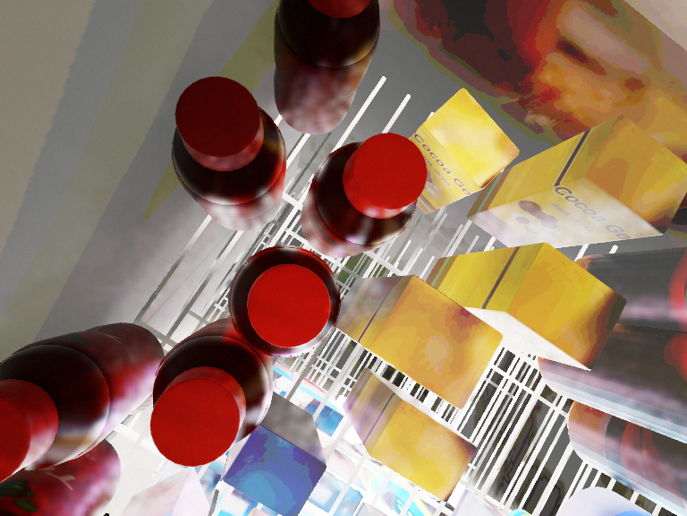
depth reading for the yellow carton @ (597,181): 7.5in
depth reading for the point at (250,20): 7.2in
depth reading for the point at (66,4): 3.6in
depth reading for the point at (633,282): 9.8in
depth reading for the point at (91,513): 8.5in
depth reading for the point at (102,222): 6.9in
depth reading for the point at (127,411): 7.9in
